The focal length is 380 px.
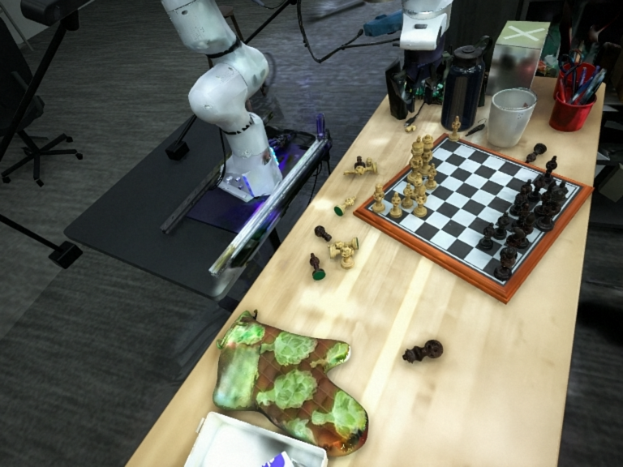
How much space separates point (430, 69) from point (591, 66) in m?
0.598

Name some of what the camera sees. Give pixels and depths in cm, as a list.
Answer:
- red pen cup [575, 115]: 94.7 cm
- white cup [513, 115]: 89.8 cm

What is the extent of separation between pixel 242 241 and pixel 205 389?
17.42 inches

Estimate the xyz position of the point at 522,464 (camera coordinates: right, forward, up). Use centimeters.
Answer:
(30.3, 54.4, -33.3)

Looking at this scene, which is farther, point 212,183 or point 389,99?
point 212,183

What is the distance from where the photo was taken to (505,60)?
1.054 meters

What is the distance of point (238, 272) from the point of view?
103.8 cm

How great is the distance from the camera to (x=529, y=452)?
0.553 metres

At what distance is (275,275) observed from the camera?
0.833m

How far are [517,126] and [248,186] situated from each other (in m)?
0.733

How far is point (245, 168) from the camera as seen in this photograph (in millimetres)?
1102

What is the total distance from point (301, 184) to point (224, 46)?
0.475m

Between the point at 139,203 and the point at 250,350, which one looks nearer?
the point at 250,350

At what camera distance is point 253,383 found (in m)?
0.655

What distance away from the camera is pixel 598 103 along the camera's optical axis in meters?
1.047

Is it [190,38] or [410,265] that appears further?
[190,38]

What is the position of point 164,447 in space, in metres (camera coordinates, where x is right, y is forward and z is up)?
(-0.247, 0.634, -0.360)

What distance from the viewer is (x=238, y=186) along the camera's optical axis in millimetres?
1183
